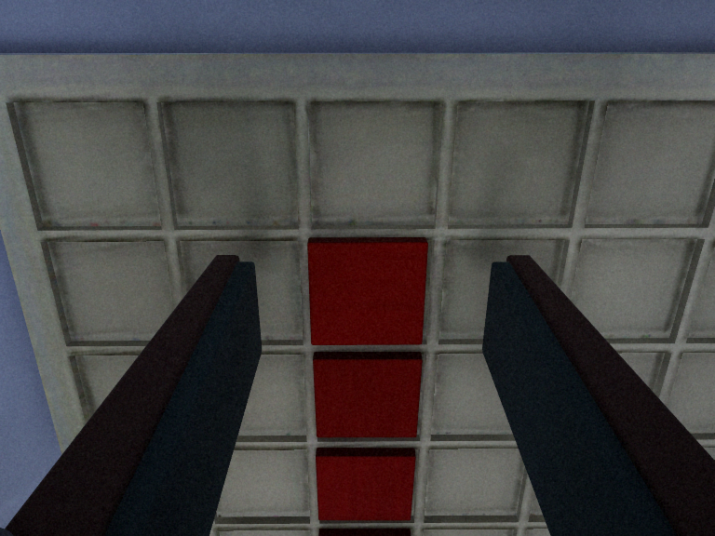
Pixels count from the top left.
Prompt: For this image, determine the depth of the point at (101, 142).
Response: 11.5 cm

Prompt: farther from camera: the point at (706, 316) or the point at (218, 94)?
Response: the point at (706, 316)

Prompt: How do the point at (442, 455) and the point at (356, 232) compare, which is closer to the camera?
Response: the point at (356, 232)

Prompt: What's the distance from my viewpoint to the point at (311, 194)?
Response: 11.9 cm

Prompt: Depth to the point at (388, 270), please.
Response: 12.1 cm

